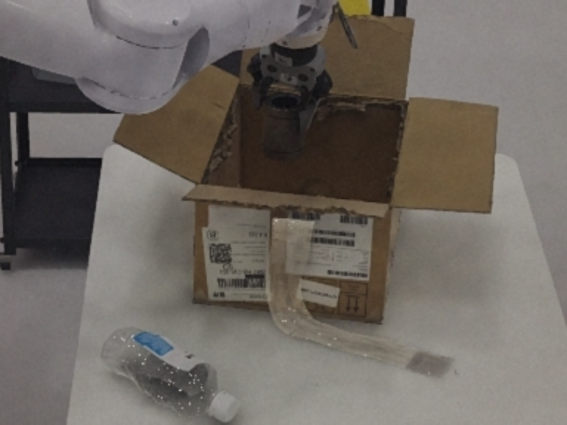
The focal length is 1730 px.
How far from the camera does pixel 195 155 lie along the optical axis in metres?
2.104

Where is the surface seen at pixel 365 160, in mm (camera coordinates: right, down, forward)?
(111, -71, 2341)

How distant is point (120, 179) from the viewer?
240.5 cm

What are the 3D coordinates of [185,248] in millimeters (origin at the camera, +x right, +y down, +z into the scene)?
(-128, 47, 2249)

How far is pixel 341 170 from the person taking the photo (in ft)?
7.723

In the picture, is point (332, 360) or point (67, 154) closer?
point (332, 360)

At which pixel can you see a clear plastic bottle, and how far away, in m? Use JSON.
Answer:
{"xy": [164, 381], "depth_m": 1.921}

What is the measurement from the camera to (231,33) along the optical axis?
174.8cm

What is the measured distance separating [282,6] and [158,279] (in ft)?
1.595

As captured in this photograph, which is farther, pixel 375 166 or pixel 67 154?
pixel 67 154

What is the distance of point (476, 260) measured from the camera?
7.400 ft

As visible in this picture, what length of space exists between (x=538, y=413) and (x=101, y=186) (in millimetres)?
733

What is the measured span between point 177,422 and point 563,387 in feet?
1.487

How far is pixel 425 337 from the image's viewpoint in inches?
82.39

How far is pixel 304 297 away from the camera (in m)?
2.108

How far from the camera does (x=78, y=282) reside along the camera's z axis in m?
3.555

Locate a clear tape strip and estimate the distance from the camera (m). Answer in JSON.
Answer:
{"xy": [282, 251], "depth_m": 2.057}

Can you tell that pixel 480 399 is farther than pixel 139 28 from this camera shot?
Yes

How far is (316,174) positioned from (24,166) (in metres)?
1.644
